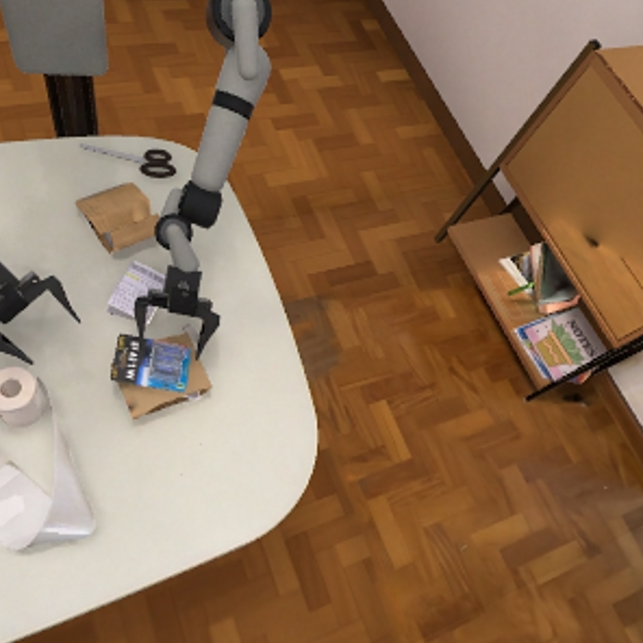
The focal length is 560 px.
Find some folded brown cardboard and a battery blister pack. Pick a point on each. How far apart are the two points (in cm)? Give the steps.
Folded brown cardboard: pixel (109, 205), depth ≈ 107.2 cm
Battery blister pack: pixel (144, 370), depth ≈ 92.5 cm
Gap across the image ≈ 32.4 cm
Depth gap = 107.2 − 92.5 = 14.7 cm
Straight-line distance = √(gap across the image² + depth gap²) = √(32.4² + 14.7²) = 35.6 cm
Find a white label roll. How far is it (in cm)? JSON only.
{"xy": [18, 387], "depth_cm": 88.1}
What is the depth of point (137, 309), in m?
0.863
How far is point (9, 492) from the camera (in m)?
0.857
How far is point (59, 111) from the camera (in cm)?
129.2
